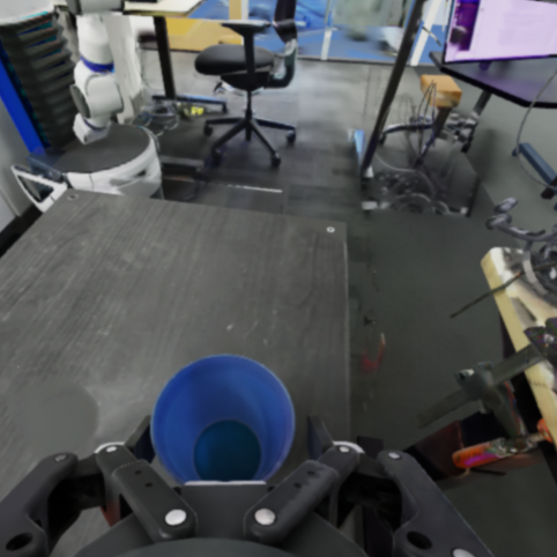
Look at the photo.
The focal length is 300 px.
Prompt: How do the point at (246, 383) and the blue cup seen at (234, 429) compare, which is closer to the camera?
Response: Should be the point at (246, 383).

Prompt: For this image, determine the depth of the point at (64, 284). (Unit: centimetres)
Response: 29.4 centimetres or so.

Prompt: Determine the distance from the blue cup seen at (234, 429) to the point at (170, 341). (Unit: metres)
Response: About 0.103 metres.

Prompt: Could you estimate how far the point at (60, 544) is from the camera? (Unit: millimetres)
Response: The depth is 140 millimetres.

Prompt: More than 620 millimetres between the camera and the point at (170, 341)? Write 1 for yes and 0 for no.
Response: 0

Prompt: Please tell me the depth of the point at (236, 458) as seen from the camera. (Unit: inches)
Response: Roughly 7.5 inches.

